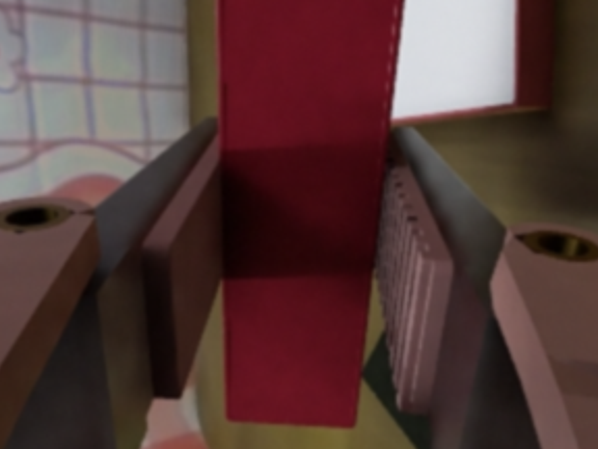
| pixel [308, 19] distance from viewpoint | 78 millimetres. |
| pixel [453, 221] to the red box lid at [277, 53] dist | 34 millimetres. |
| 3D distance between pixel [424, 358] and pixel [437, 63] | 209 millimetres. |
